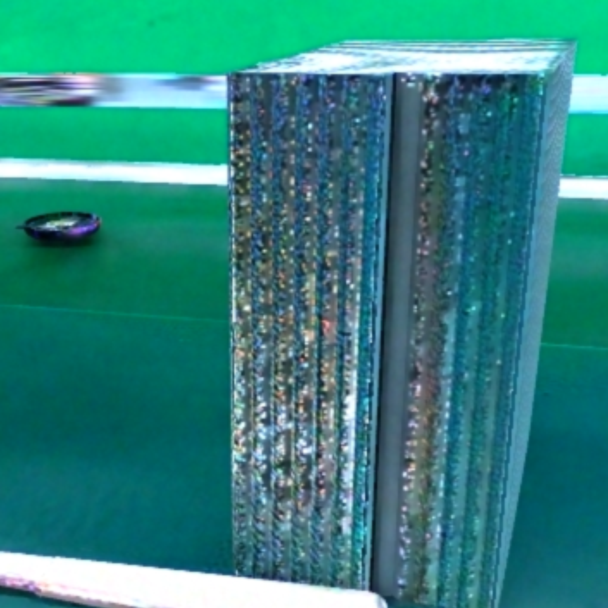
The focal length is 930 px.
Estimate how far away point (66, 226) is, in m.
0.510
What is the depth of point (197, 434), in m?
0.293
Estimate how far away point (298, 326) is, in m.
0.196
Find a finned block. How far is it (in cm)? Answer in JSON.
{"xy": [412, 188], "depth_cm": 18.3}
